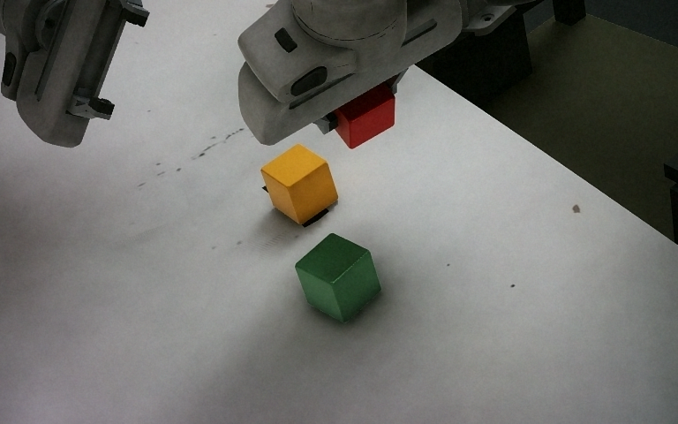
Looking through the camera, the spot at (63, 306) is about 114.8 cm away.
Looking through the camera, the yellow block at (297, 182) is about 112.6 cm away.
Looking through the camera, the spot at (43, 133) is about 115.1 cm away.
